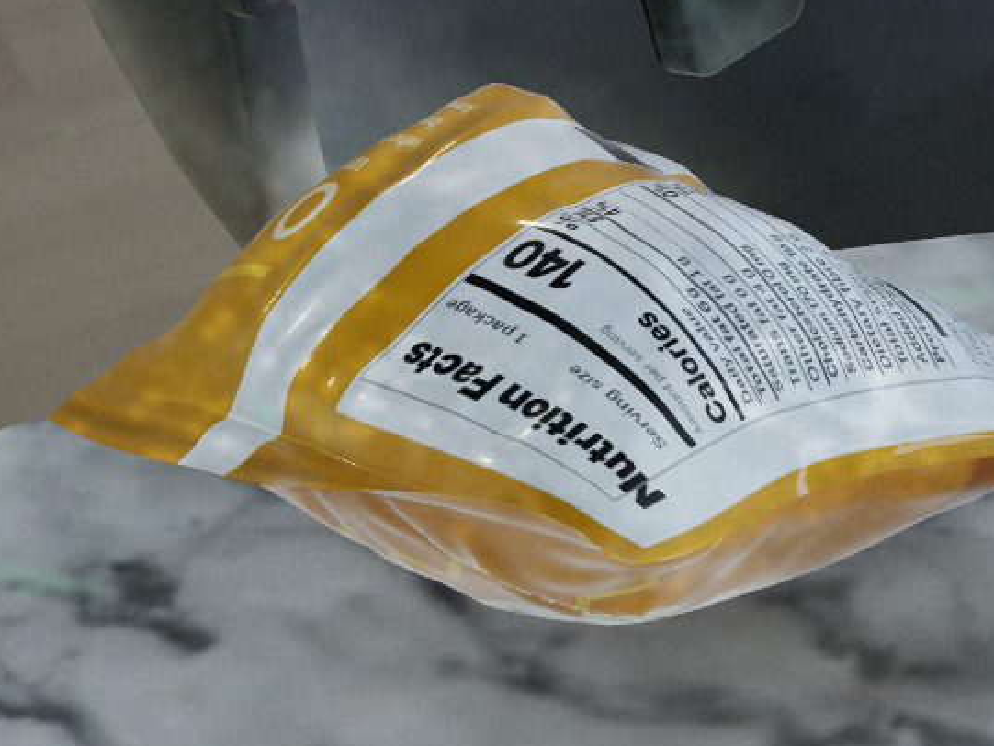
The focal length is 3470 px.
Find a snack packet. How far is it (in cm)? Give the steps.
Location: (620, 379)
Edge pixels: (530, 615), (707, 189)
Apparent span = sqrt((707 - 530)^2 + (615 - 189)^2) = 461 px
Actual span ≈ 6.5 cm
Distance = focal length * actual span / apparent span = 3470 * 6.5 / 461 = 48.9 cm
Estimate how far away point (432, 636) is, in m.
0.528
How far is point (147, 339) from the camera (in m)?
1.886
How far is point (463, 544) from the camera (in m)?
0.450
